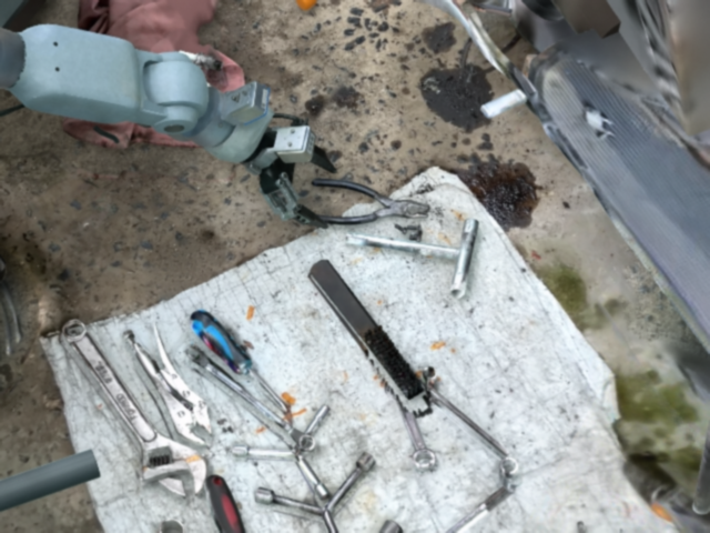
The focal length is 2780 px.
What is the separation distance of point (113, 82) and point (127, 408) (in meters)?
0.430

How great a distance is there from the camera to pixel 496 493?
11.554 ft

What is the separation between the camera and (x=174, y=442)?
11.674ft

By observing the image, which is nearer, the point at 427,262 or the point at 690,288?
the point at 690,288

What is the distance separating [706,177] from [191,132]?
2.215 ft

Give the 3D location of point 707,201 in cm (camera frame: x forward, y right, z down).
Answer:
(336.4, 42.5, -7.8)

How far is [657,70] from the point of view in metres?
3.440

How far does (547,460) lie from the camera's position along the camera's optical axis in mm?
3550

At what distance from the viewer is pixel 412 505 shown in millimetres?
3521

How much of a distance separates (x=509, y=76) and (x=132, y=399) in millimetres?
650

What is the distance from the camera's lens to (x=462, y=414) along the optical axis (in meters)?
3.571

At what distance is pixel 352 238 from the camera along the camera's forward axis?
371.1 centimetres

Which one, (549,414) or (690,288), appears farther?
(549,414)

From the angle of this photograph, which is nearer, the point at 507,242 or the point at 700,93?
the point at 700,93

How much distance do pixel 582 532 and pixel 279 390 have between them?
0.439m

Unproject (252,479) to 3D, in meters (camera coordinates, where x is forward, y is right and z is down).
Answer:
(3.545, -0.131, 0.270)

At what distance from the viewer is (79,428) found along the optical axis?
3.589m
